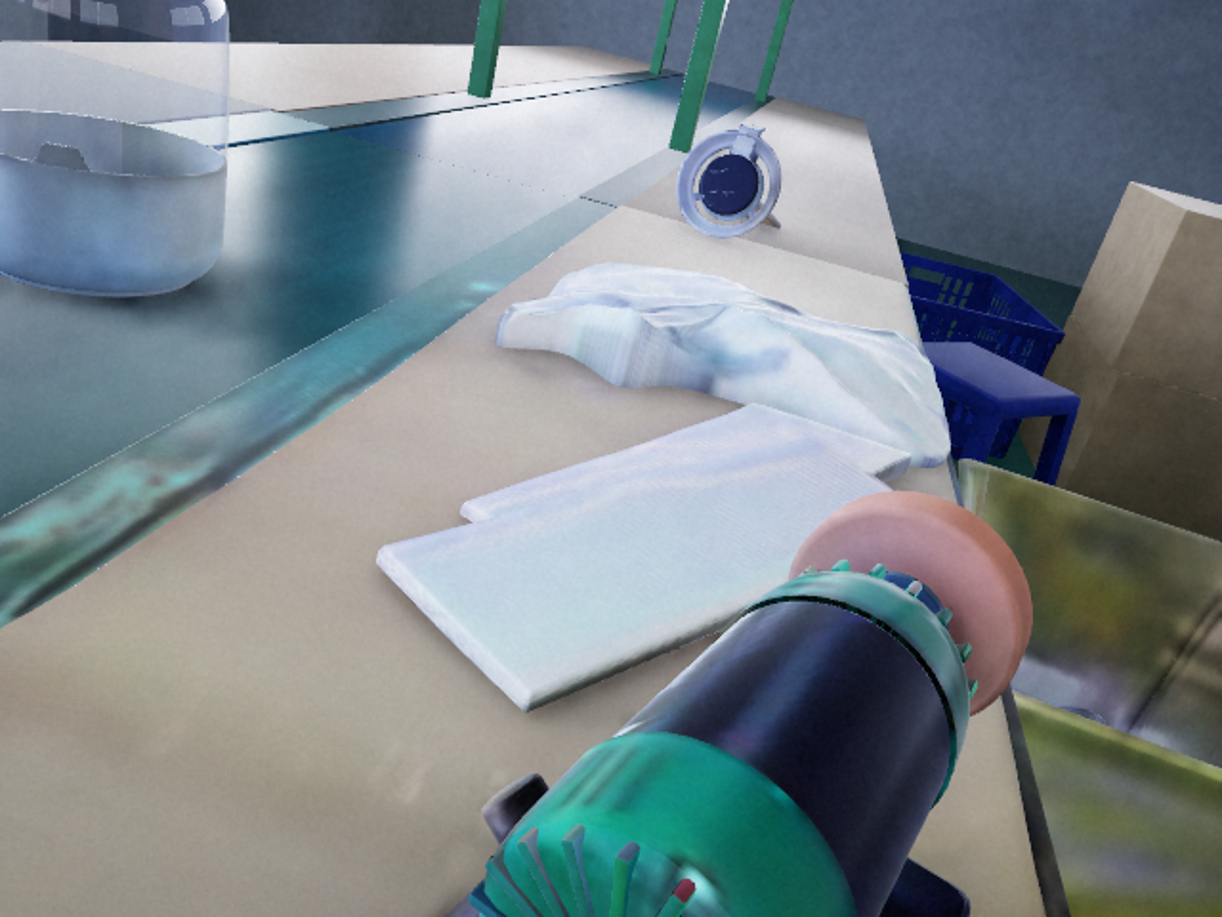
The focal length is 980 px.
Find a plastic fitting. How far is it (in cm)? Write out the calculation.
Location: (739, 186)
Endpoints: (676, 192), (780, 172)
Size in the image = sqrt((780 - 676)**2 + (192 - 172)**2) = 106 px
True size ~ 13.1 cm
Depth = focal length * true size / size in the image = 980 * 13.1 / 106 = 121.1 cm
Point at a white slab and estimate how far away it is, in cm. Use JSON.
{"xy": [604, 551], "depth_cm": 44.7}
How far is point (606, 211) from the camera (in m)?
1.24
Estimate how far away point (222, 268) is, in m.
0.74
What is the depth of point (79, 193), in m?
0.59
